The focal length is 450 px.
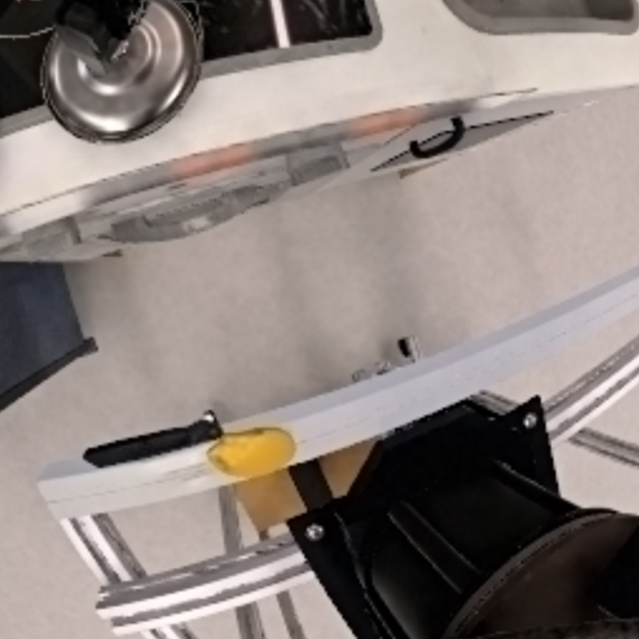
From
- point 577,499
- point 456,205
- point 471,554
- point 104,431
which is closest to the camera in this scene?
point 471,554

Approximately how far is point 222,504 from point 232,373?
328mm

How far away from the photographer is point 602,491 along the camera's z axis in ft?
4.06

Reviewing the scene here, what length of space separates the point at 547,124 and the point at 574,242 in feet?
1.13

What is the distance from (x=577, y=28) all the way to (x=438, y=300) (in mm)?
775

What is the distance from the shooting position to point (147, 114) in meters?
0.19

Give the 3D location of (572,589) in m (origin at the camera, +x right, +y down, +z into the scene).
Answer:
(0.069, 0.088, 0.107)

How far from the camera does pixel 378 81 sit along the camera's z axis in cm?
22.9

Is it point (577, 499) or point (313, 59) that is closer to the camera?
point (313, 59)

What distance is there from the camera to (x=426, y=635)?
123 millimetres

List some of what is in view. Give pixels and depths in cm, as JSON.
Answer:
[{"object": "oven door", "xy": [250, 189], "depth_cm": 36.6}]

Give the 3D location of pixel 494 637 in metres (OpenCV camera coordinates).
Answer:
(0.037, 0.084, 0.090)

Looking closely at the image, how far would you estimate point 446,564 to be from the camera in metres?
0.13

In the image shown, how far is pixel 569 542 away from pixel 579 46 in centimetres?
34.4

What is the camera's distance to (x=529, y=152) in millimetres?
1020

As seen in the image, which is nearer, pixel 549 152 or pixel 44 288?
pixel 44 288

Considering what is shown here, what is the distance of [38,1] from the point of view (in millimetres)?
174

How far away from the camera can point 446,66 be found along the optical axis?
0.24 metres
